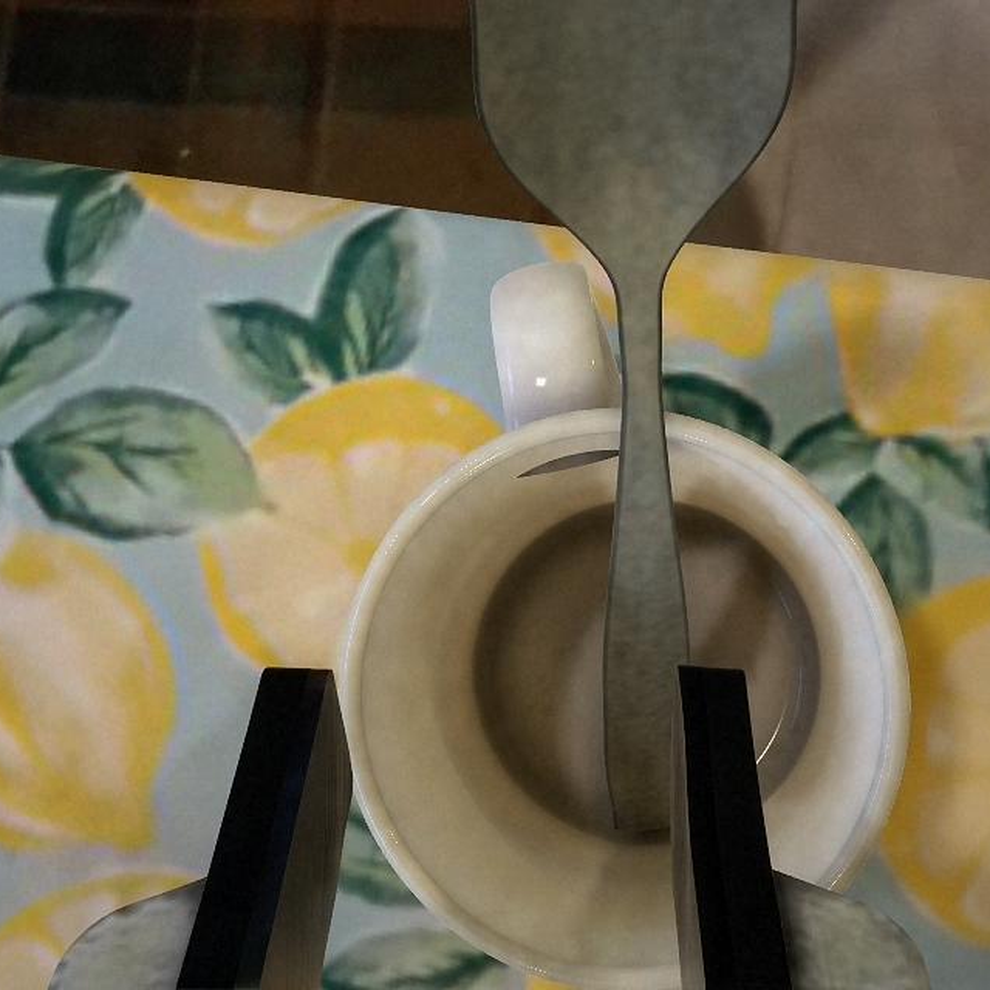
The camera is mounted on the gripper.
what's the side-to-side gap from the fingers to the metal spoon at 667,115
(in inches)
right 0.7
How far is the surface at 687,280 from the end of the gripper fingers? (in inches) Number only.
6.7
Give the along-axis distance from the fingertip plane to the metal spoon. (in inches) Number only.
2.7
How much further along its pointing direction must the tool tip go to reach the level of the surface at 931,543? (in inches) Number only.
4.5
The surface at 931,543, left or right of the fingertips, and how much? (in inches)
right 3.3
